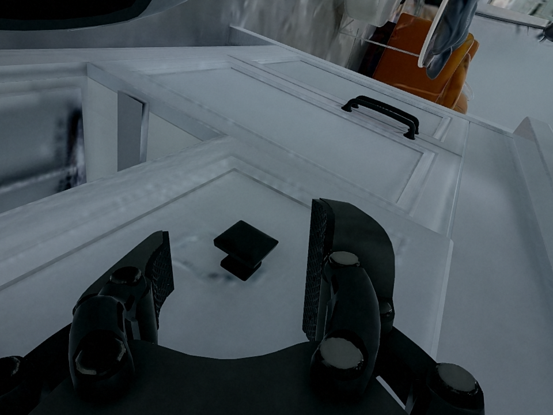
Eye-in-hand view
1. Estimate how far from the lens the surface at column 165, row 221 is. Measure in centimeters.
20.1 cm
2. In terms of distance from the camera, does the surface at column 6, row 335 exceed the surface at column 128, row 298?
yep
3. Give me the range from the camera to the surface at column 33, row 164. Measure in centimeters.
38.9 cm
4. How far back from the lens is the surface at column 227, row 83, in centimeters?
49.7 cm
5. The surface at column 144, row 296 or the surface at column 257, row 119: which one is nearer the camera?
the surface at column 144, row 296
